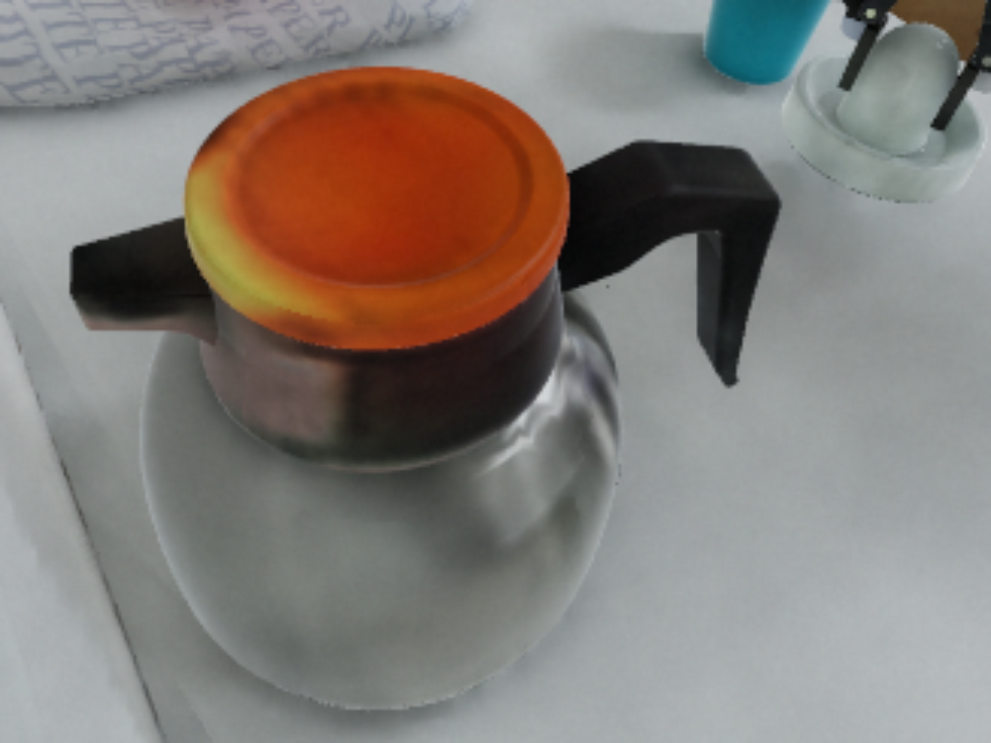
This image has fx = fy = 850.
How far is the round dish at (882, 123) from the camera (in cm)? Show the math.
Real span ≈ 7.2 cm
Edge pixels: (862, 67), (911, 202)
Apparent span = √((911 − 862)² + (202 − 67)²) = 144 px
Depth = focal length × real span ÷ apparent span = 850 × 7.2 ÷ 144 = 42.5 cm
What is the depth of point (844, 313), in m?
0.440
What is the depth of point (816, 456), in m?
0.382
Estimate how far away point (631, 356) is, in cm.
40.8
